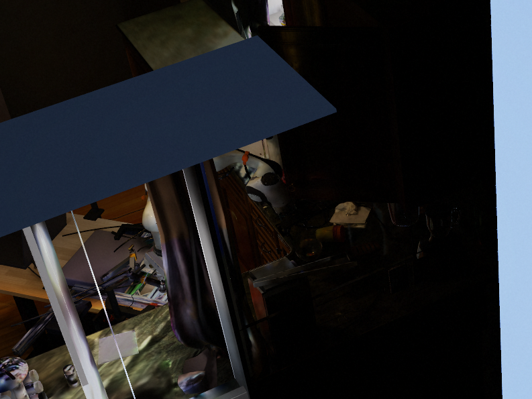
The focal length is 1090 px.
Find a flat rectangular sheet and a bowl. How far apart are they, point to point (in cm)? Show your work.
Flat rectangular sheet: pixel (355, 218), depth: about 496.0 cm
Bowl: pixel (301, 246), depth: about 478.9 cm
Gap in the image plane: about 27.1 cm
Depth gap = 496.0 - 478.9 = 17.1 cm
Distance = sqrt(gap in the image plane^2 + depth gap^2) = sqrt(27.1^2 + 17.1^2) = 32.0 cm
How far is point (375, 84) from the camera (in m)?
3.83
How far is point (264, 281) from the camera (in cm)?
408.4
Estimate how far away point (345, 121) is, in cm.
396.1
